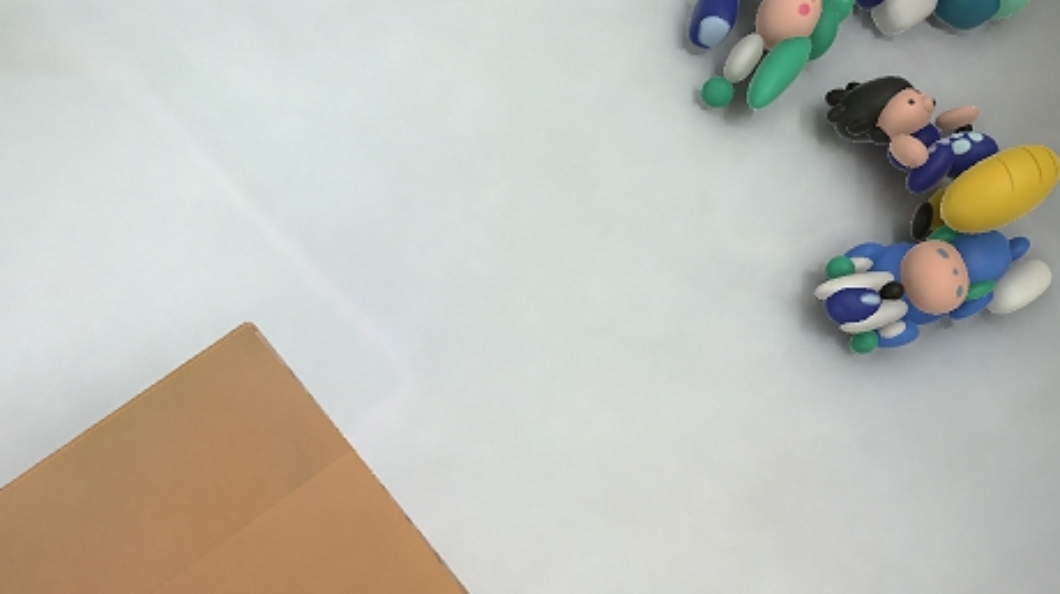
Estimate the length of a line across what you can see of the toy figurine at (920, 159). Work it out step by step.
True span ≈ 7.4 cm
Opposite edges: (829, 109), (1021, 216)
Span in pixels = √((1021 - 829)² + (216 - 109)²) = 220 px
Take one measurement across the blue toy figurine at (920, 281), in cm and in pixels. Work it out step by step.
True span ≈ 7.2 cm
Opposite edges: (827, 311), (1027, 249)
Span in pixels = √((1027 - 827)² + (311 - 249)²) = 209 px
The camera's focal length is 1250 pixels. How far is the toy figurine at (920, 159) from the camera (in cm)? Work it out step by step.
Depth = focal length × true span / span in pixels = 1250 × 7.4 / 220 = 42.0 cm
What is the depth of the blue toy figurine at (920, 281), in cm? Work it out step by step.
Depth = focal length × true span / span in pixels = 1250 × 7.2 / 209 = 43.1 cm
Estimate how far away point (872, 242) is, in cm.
42.2
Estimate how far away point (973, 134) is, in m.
0.417
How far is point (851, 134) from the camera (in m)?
0.439
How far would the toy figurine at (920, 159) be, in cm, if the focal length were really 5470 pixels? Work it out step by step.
Depth = focal length × true span / span in pixels = 5470 × 7.4 / 220 = 184.0 cm
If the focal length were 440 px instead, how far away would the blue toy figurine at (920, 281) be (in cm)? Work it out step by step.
Depth = focal length × true span / span in pixels = 440 × 7.2 / 209 = 15.2 cm
